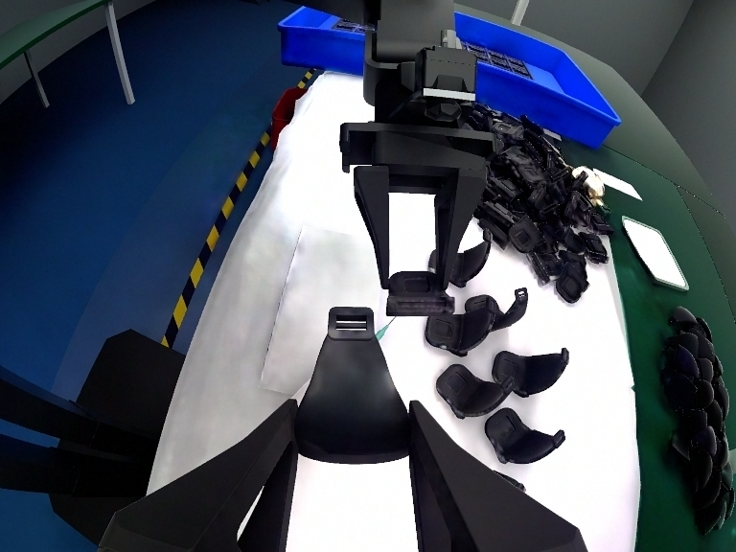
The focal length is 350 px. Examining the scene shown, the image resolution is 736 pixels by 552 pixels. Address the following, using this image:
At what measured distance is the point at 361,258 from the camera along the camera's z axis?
1.174 feet

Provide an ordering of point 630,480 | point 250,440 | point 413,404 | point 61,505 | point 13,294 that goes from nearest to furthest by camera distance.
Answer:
1. point 250,440
2. point 413,404
3. point 630,480
4. point 61,505
5. point 13,294

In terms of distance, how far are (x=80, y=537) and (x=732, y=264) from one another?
6.760 ft

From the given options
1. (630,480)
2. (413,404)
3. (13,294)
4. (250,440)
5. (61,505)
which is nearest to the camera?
(250,440)

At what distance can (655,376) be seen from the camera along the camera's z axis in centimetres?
33.3

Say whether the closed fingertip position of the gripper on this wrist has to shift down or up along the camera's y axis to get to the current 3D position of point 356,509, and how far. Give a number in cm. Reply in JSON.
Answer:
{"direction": "down", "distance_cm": 13.6}

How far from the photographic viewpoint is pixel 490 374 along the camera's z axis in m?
0.31

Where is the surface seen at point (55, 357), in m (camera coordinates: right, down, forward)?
(-1.196, 0.313, 0.922)

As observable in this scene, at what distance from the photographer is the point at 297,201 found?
1.287ft

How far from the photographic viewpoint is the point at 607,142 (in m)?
0.66

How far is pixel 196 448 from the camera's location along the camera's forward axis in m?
0.24

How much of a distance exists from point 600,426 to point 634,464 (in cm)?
7.3

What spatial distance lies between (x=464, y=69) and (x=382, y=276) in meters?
0.13

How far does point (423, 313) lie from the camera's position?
0.21 meters

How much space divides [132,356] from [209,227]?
2.281 feet

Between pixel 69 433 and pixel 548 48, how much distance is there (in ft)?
4.62

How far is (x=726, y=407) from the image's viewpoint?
0.28 meters

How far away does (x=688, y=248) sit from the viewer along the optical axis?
50.3 cm

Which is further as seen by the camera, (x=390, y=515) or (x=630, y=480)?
(x=630, y=480)

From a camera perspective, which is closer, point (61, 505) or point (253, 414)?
point (253, 414)

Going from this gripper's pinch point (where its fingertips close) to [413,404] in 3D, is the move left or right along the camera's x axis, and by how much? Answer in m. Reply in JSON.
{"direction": "right", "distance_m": 0.020}

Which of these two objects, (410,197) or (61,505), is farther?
(61,505)

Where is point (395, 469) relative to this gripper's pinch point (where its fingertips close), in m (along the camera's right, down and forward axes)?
(0.027, 0.110, 0.140)

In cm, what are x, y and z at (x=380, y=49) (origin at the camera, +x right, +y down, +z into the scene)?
(0.9, -15.9, 20.8)

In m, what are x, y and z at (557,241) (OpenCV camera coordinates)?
(0.251, -0.045, 0.413)

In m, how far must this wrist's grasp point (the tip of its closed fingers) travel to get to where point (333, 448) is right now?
0.01

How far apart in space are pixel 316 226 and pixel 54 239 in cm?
166.5
